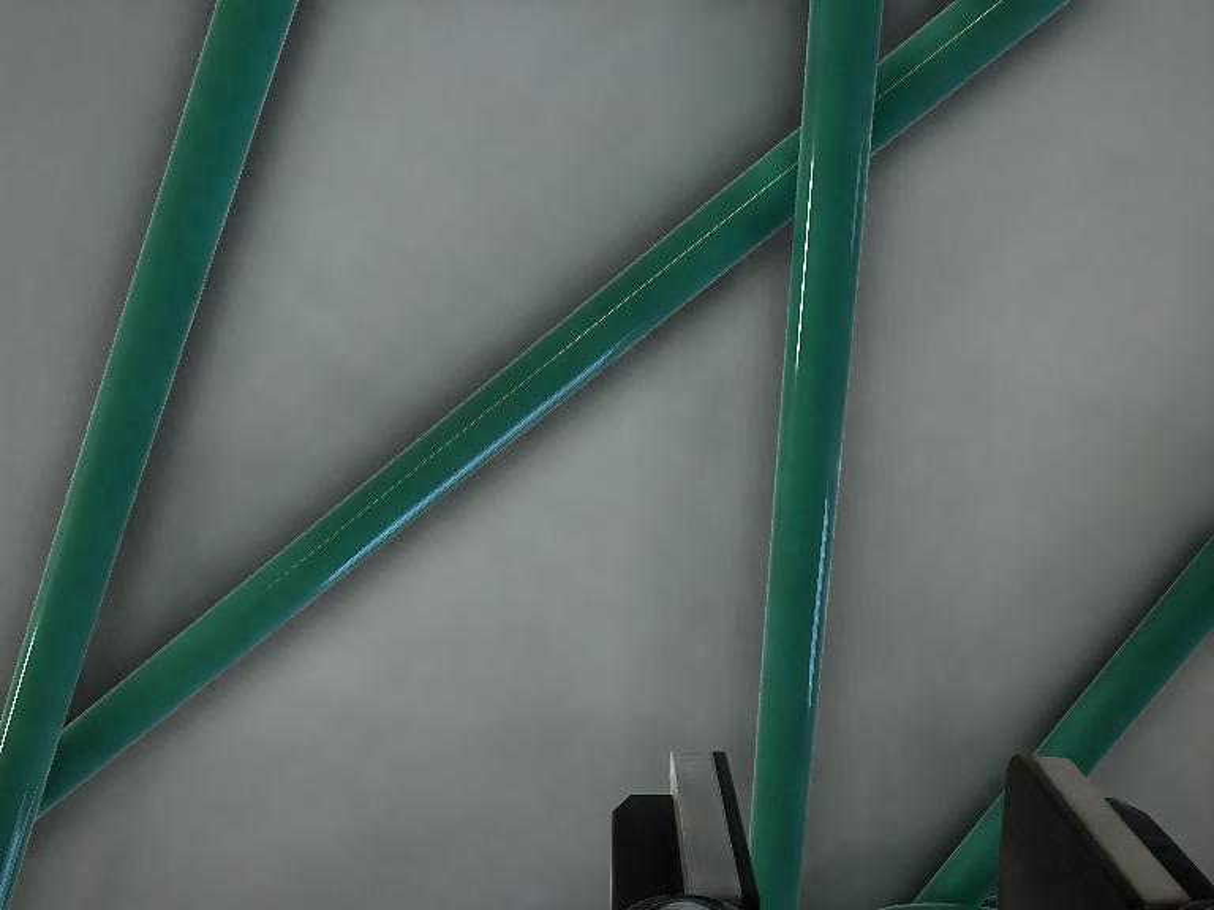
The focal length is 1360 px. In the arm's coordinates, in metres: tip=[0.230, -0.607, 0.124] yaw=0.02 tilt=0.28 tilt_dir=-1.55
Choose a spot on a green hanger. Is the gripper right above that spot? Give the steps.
Green hanger: at (234, 41)
Where the gripper would land: (805, 615)
Offset right in the picture ≈ -0.073 m
Offset up in the picture ≈ 0.084 m
Picture right, in the arm's axes = (cos(yaw), sin(yaw)) = (cos(0.02), sin(0.02)) = (1.000, 0.020)
Picture up, in the arm's axes = (-sin(yaw), cos(yaw)) = (-0.020, 1.000)
Move = offset right × picture right + offset up × picture up = -0.073 × (1.000, 0.020) + 0.084 × (-0.020, 1.000) = (-0.075, 0.083) m
Goal = tip + move = (0.230, -0.607) + (-0.075, 0.083) = (0.155, -0.524) m
Distance to move = √((-0.075)² + 0.083²) = 0.112 m
Lined up (within 0.02 m)? 0.112 ≥ 0.02, so no
